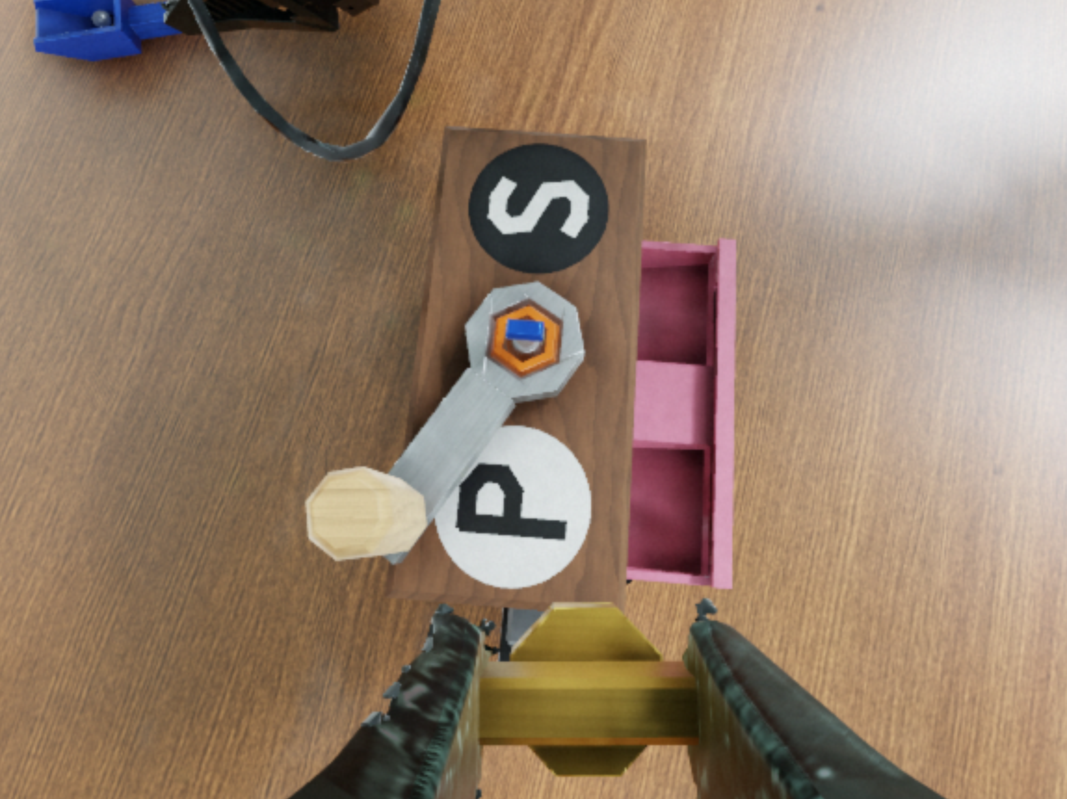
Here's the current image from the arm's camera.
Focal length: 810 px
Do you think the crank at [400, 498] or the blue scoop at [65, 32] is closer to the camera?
the crank
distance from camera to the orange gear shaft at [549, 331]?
19.9 centimetres
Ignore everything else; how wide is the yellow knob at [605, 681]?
2.5 centimetres
